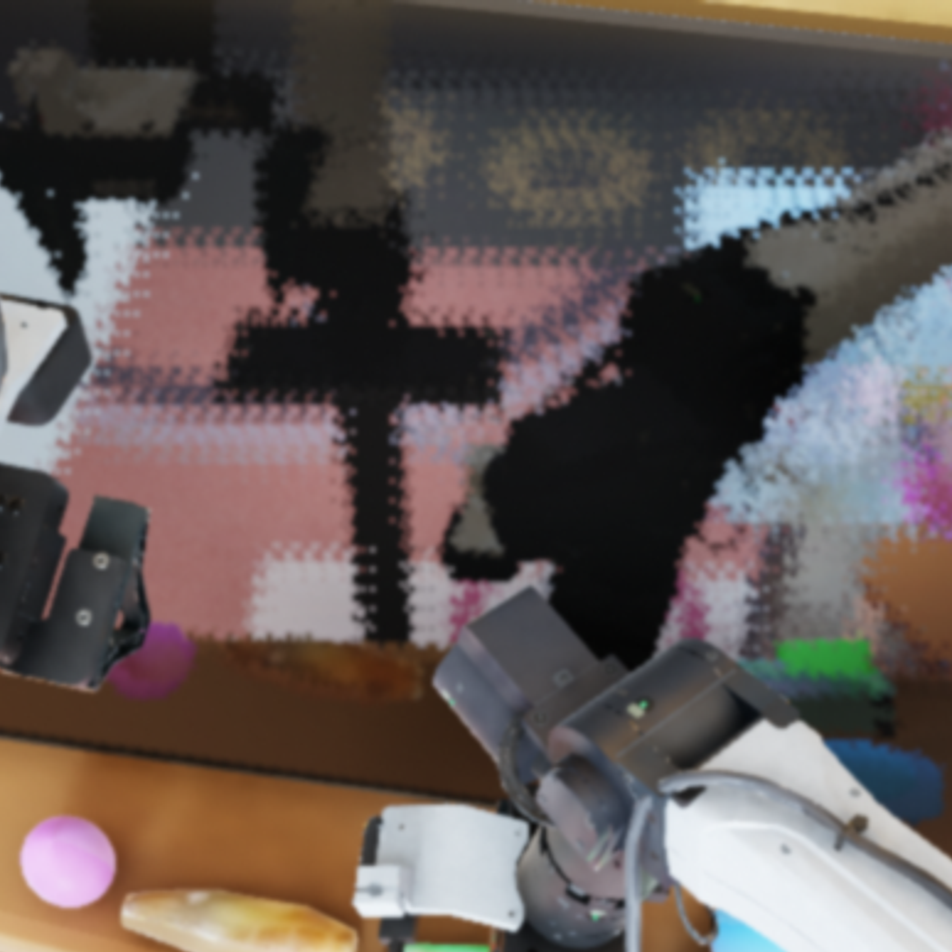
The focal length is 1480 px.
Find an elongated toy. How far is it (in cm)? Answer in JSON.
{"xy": [289, 928], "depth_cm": 79.6}
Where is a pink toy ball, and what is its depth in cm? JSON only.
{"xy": [62, 862], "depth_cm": 80.0}
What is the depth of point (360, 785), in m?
0.850
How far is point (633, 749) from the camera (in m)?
0.532
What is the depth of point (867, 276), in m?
0.533
